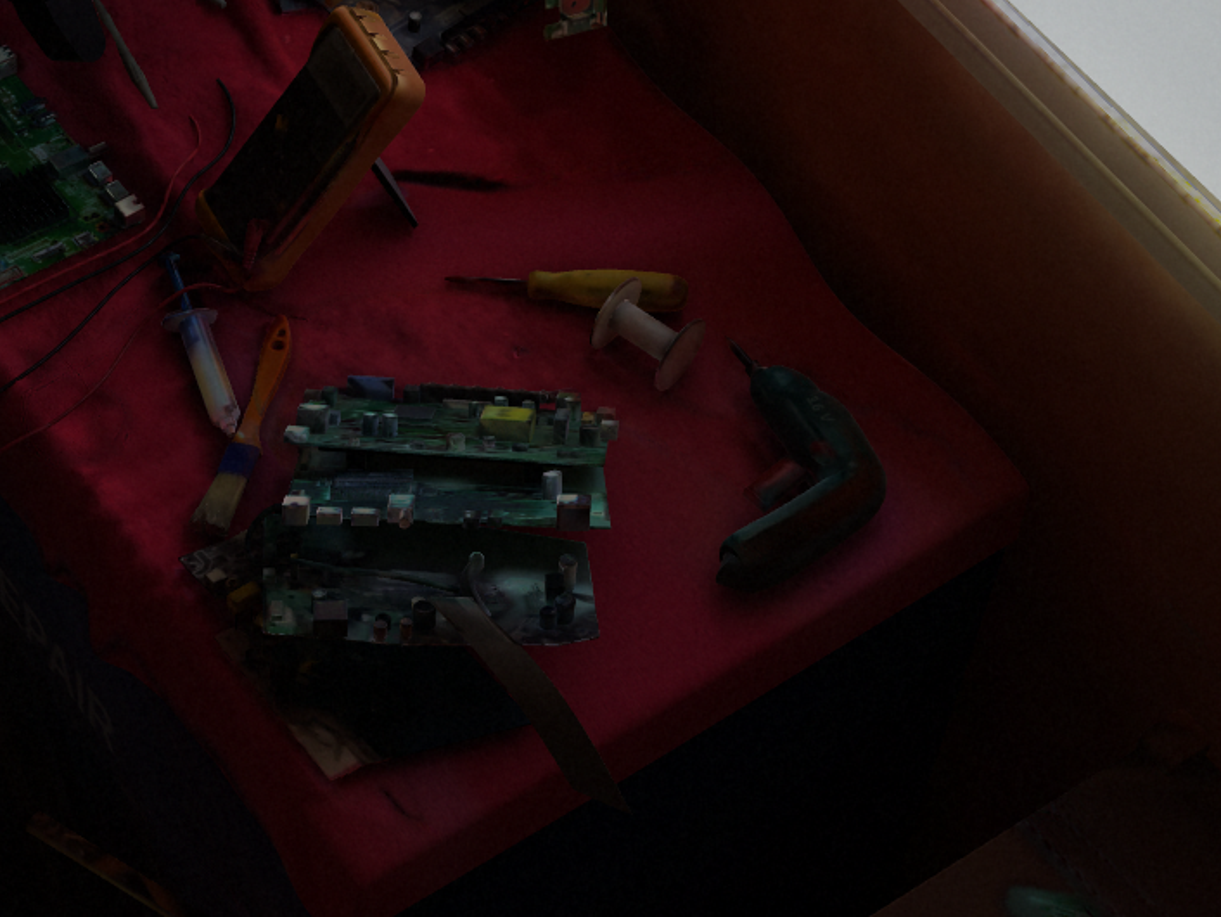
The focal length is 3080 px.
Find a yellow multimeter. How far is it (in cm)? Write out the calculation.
Location: (317, 108)
Edges: (249, 290), (413, 66)
Size in pixels = √((413 − 249)² + (290 − 66)²) = 278 px
True size ≈ 19.1 cm
Distance = focal length × true size ÷ size in pixels = 3080 × 19.1 ÷ 278 = 211.6 cm
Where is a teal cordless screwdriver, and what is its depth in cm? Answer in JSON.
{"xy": [818, 518], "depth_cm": 195.3}
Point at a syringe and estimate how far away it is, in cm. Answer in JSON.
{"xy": [203, 339], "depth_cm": 200.8}
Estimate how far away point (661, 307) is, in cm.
208.6
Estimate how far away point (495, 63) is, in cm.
223.9
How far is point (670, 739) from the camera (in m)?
1.932
